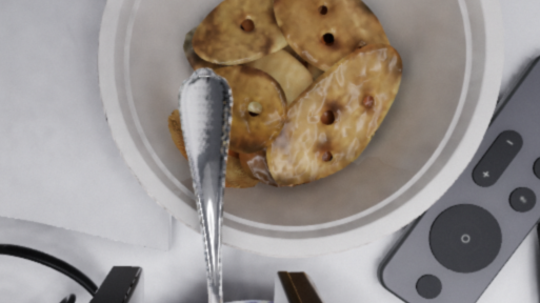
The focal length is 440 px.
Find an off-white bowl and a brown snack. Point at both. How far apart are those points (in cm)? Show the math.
Off-white bowl: pixel (293, 222), depth ≈ 17.8 cm
Brown snack: pixel (356, 124), depth ≈ 20.6 cm
Difference across the image ≈ 5.7 cm
Depth difference = 20.6 - 17.8 = 2.8 cm
Total distance = √(difference across the image² + depth difference²) = √(5.7² + 2.8²) = 6.4 cm
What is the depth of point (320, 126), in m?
0.204
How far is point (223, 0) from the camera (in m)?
0.209
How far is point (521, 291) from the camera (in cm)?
22.0
